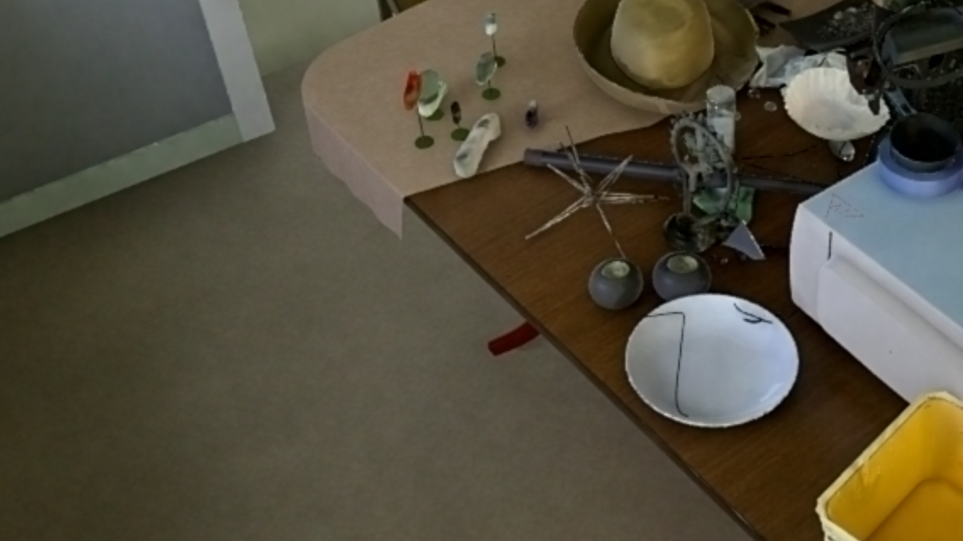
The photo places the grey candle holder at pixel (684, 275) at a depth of 1.86 m.
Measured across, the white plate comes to 0.22 m.
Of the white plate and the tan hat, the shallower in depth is the white plate.
